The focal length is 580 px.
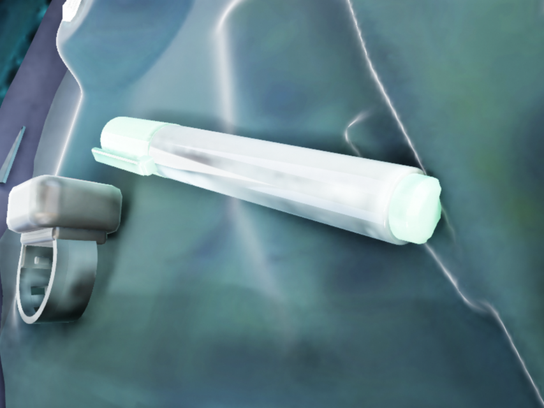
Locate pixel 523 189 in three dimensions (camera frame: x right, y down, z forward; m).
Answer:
(0.048, -0.003, 0.112)

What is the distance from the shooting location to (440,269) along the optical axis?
0.117 meters

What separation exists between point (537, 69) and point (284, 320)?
7.7cm

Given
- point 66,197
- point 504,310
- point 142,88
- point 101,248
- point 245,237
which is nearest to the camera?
point 504,310

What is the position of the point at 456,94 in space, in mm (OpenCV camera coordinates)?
(41, -24, 130)

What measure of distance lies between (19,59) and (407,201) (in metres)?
0.238

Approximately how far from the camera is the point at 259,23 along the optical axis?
0.187 metres

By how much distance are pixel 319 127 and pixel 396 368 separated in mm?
68

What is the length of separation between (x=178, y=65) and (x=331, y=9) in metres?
0.070

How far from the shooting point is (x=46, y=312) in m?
0.180

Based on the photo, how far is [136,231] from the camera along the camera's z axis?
0.636ft

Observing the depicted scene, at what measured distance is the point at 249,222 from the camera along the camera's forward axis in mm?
153

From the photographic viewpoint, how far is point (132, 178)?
20.9 cm

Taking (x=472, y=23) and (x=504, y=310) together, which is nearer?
(x=504, y=310)

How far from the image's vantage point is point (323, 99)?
0.159m

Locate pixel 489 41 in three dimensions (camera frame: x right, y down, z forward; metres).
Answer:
(0.049, -0.037, 0.132)

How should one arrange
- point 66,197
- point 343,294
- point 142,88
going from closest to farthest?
1. point 343,294
2. point 66,197
3. point 142,88

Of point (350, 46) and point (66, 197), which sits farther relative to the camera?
point (66, 197)

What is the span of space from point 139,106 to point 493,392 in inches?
6.61

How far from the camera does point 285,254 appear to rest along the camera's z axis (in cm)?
13.9

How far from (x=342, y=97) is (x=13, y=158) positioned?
18.1 cm

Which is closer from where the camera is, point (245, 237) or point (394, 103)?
point (394, 103)

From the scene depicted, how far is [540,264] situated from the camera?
10.2 cm
